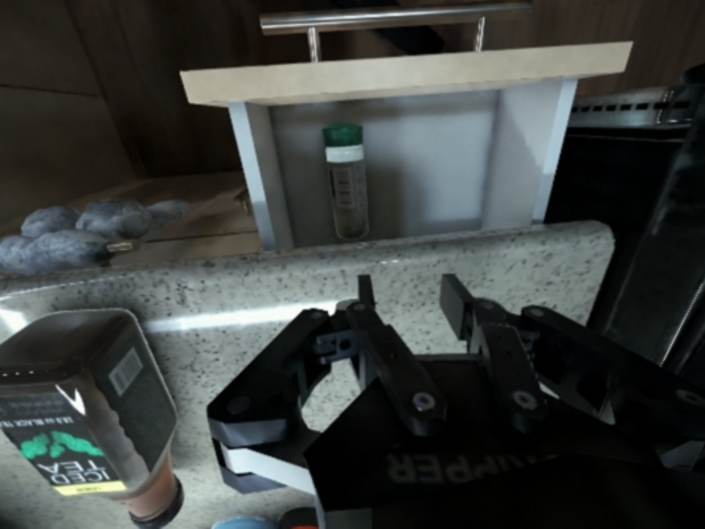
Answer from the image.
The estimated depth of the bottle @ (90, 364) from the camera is 172 millimeters.
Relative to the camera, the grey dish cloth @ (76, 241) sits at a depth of 261 millimeters.
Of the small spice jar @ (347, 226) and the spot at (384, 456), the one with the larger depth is the small spice jar @ (347, 226).
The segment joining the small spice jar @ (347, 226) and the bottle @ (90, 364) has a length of 227 millimeters.
